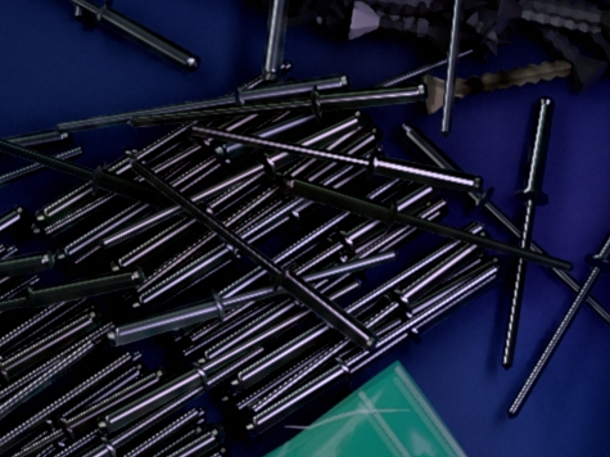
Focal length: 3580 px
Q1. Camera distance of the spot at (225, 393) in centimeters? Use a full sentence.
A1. The z-distance from the camera to the spot at (225, 393) is 57.3 cm.

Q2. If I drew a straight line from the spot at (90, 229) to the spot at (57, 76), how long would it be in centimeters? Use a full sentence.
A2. Between the spot at (90, 229) and the spot at (57, 76), the distance is 3.2 cm.

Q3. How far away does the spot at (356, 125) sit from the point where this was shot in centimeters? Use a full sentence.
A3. Seen from the camera, the spot at (356, 125) lies at a depth of 57.9 cm.

